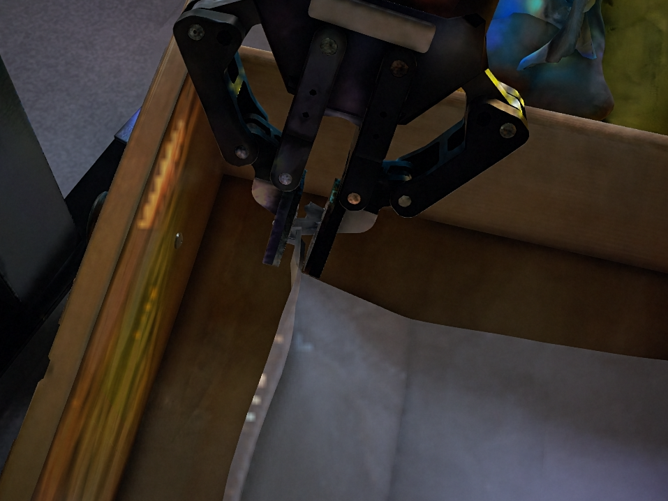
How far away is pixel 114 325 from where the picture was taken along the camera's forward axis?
14.38 inches

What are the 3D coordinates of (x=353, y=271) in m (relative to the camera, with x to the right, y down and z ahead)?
(0.010, 0.011, 0.481)

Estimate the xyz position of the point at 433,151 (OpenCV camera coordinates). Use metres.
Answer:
(0.039, -0.038, 0.356)

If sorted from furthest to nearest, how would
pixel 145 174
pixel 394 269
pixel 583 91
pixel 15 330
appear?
pixel 15 330, pixel 583 91, pixel 394 269, pixel 145 174

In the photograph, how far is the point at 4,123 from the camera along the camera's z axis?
2.592ft

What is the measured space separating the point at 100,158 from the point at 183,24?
2.654 ft

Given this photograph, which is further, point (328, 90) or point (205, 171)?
point (205, 171)

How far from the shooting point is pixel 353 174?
340 mm

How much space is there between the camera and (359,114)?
1.086 ft

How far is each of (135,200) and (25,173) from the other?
1.786 ft

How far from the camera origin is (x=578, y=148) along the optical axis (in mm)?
408

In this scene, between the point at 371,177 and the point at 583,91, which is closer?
the point at 371,177

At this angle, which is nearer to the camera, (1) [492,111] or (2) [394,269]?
(1) [492,111]

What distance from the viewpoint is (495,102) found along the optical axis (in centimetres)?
32.3

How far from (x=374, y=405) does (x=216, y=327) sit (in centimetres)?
9.2

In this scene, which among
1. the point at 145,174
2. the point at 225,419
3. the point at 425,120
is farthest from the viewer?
the point at 225,419

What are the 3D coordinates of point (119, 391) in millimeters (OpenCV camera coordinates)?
(-92, 60, 393)

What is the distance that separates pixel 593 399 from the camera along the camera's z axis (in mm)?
452

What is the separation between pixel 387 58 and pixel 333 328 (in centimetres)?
16.2

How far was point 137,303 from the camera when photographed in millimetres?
391

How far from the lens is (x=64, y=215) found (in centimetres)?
97.4

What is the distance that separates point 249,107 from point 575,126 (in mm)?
144

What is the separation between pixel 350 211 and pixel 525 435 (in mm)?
161
